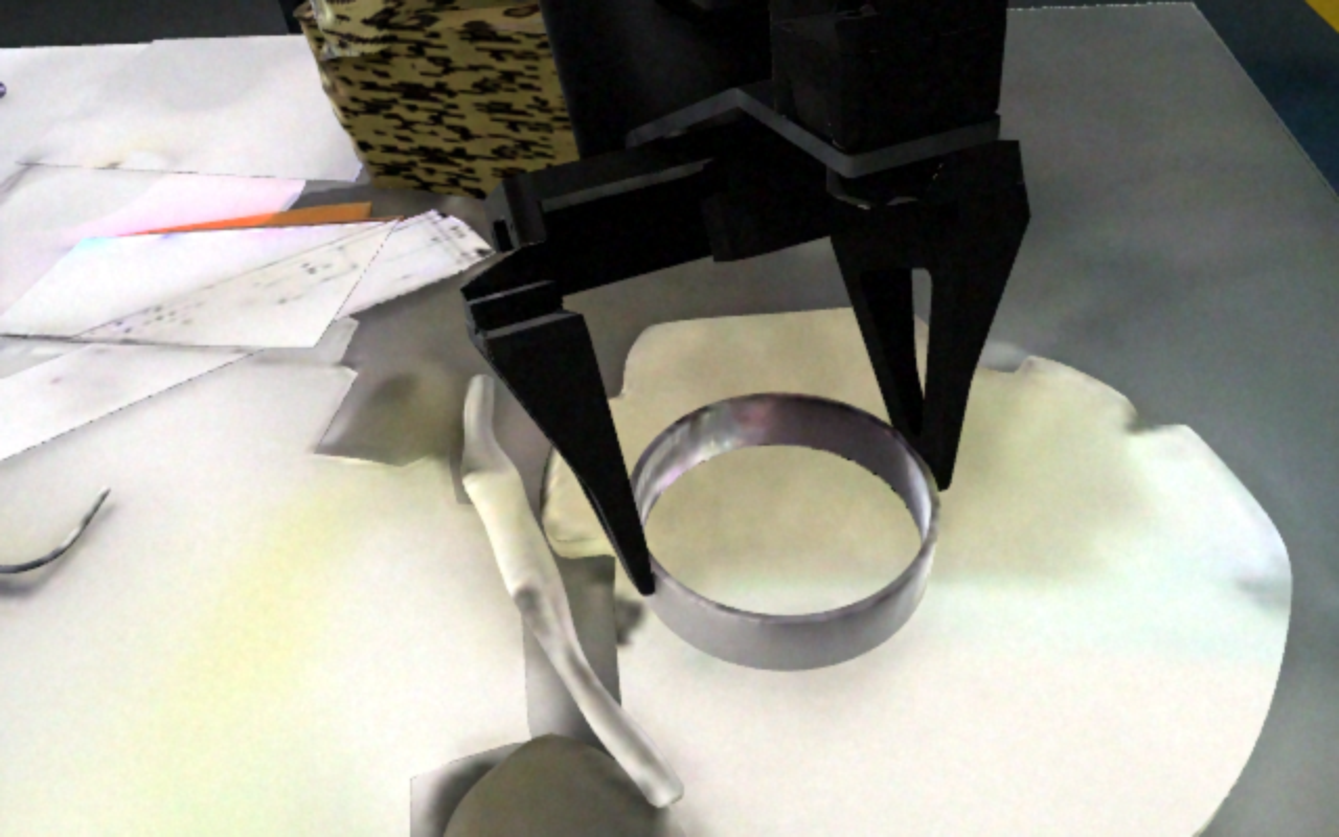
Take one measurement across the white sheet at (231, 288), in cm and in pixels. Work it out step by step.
Physical size ≈ 16.3 cm
Opposite edges: (18, 300), (357, 281)
Size in pixels = √((357 - 18)² + (300 - 281)²) = 340 px
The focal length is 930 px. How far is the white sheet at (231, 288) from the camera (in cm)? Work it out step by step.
Distance = focal length × physical size / size in pixels = 930 × 16.3 / 340 = 44.6 cm
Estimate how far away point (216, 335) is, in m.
0.397
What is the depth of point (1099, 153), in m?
0.456
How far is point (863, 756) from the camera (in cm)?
22.4
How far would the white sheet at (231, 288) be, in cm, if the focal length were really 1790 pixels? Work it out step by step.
Distance = focal length × physical size / size in pixels = 1790 × 16.3 / 340 = 85.8 cm
